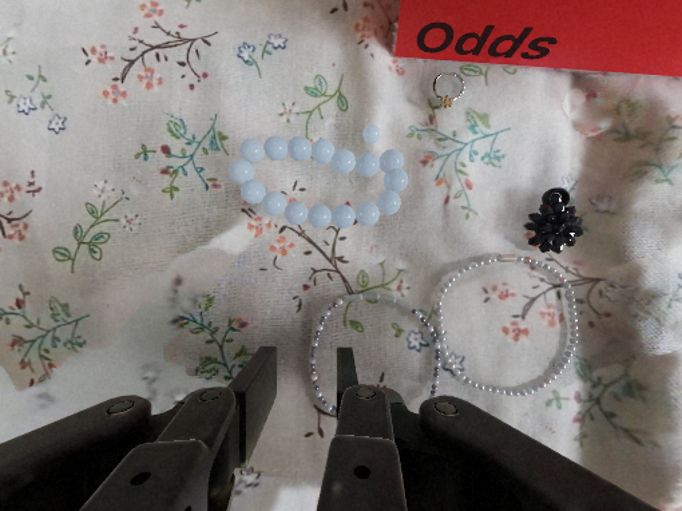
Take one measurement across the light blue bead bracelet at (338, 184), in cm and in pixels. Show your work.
True span ~ 7.8 cm
Opposite edges: (228, 172), (399, 192)
Span in the image = sqrt((399 - 228)**2 + (192 - 172)**2) = 172 px
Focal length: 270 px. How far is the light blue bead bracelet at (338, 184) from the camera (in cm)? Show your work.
Distance from the camera = focal length * true span / span in the image = 270 * 7.8 / 172 = 12.2 cm
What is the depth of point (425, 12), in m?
0.11
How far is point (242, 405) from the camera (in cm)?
7.5
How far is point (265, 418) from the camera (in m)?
0.10
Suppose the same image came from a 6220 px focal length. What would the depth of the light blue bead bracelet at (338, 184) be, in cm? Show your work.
Distance from the camera = focal length * true span / span in the image = 6220 * 7.8 / 172 = 282.1 cm
